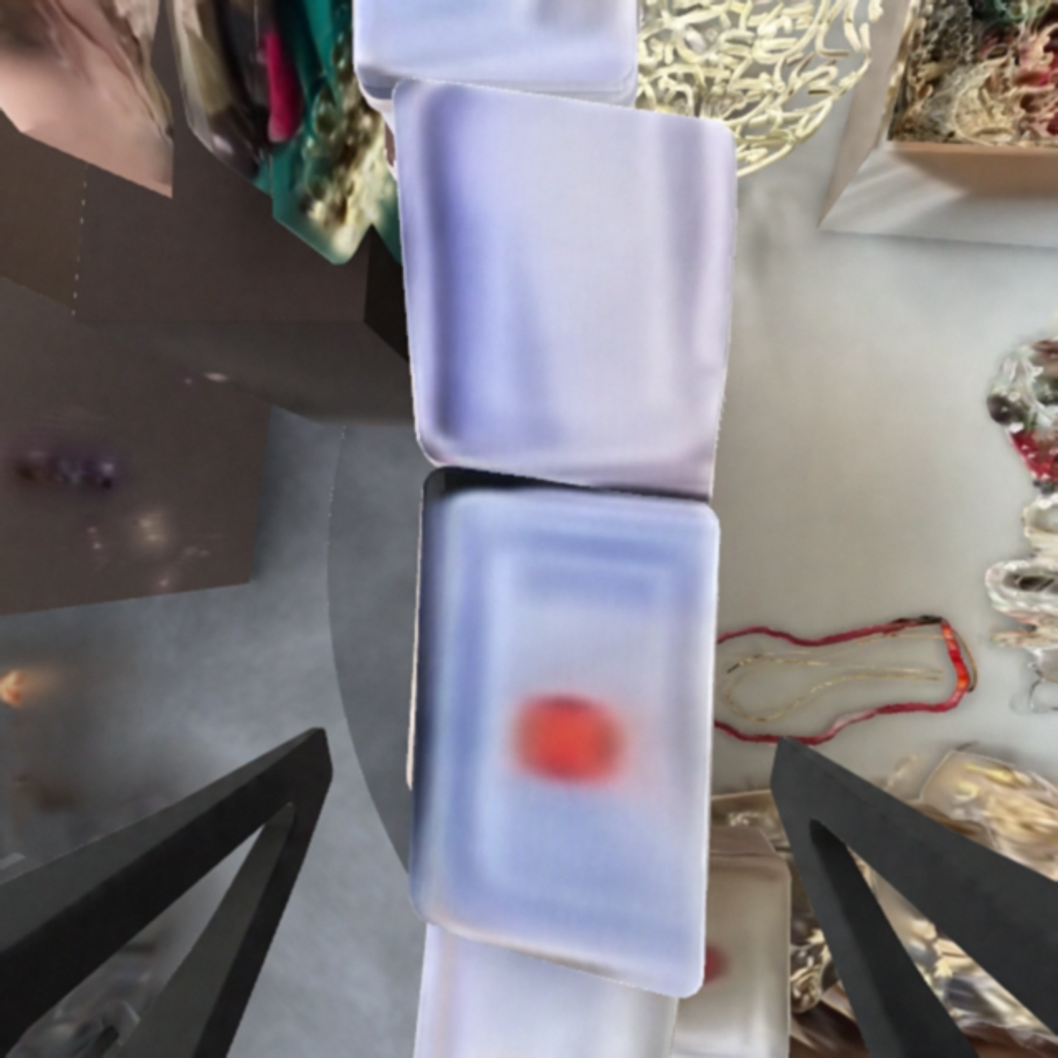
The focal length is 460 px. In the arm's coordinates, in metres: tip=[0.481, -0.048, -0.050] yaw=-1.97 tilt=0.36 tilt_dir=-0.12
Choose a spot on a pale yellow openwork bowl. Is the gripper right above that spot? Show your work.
Pale yellow openwork bowl: pixel (822, 86)
Spot straight below the gripper: (549, 742)
Error right in the picture ~ 0.154 m
Error up in the picture ~ 0.337 m
Picture right, in the arm's axes = (cos(yaw), sin(yaw)) = (cos(-1.97), sin(-1.97)) = (-0.389, -0.921)
Picture up, in the arm's axes = (-sin(yaw), cos(yaw)) = (0.921, -0.389)
Move = error right * picture right + error up * picture up = 0.154 * (-0.389, -0.921) + 0.337 * (0.921, -0.389) = (0.250, -0.273) m
Goal = tip + move = (0.481, -0.048) + (0.250, -0.273) = (0.731, -0.321) m
Length of the move = sqrt(0.250**2 + (-0.273)**2) = 0.370 m
Lined up (within 0.02 m)? 0.370 >= 0.02, so no
